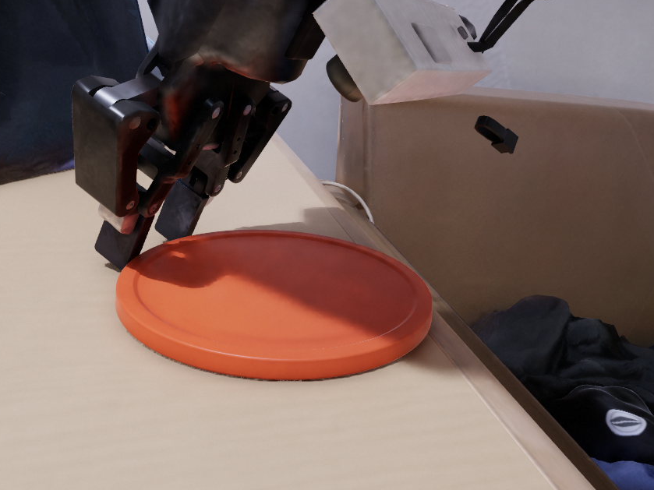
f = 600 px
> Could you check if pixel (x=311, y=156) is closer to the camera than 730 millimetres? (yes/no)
no
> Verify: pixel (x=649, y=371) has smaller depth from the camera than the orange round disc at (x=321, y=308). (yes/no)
no
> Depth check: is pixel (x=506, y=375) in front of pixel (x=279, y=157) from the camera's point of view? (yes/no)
yes
